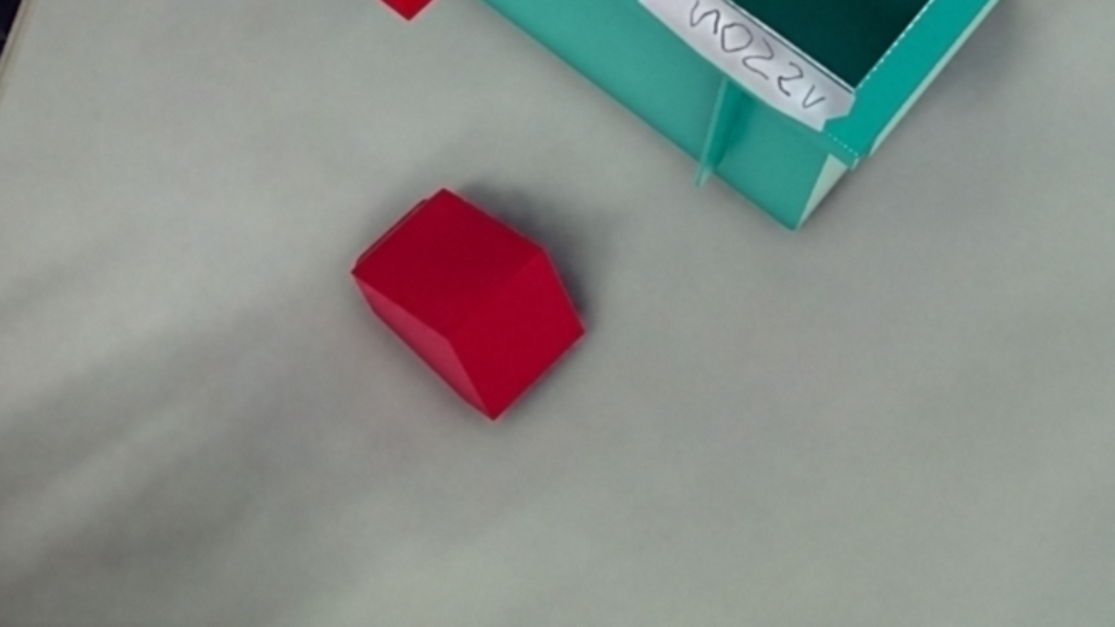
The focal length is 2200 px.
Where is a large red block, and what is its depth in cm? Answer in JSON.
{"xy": [470, 319], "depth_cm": 50.4}
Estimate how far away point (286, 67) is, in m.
0.56
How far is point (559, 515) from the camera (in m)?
0.52
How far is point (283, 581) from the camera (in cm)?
50.9
